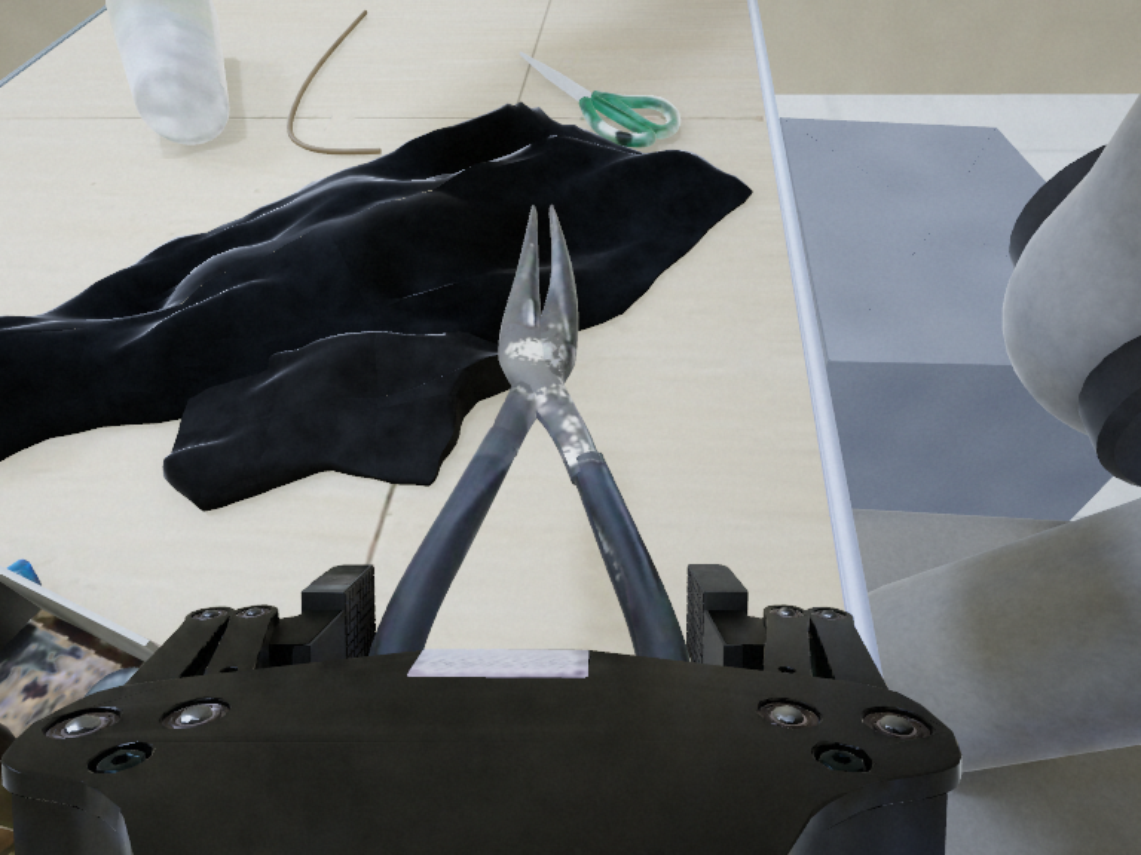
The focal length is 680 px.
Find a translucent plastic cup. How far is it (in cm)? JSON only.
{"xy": [162, 74], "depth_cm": 42.1}
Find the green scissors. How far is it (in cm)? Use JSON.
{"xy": [617, 104], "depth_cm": 45.4}
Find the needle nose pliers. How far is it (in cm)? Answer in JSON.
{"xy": [529, 334], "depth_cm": 17.7}
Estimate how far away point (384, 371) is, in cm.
29.1
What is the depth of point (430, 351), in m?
0.292
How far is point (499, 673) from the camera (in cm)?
7.8
